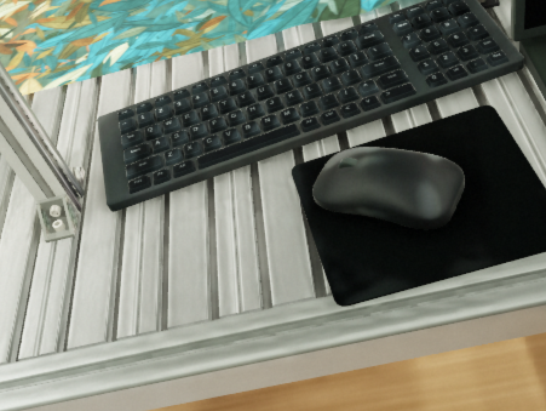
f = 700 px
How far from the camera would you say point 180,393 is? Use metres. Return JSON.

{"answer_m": 0.507}

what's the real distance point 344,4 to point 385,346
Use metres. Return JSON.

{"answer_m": 0.394}

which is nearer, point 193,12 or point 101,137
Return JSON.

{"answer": "point 101,137"}

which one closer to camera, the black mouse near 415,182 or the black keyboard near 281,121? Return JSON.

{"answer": "black mouse"}

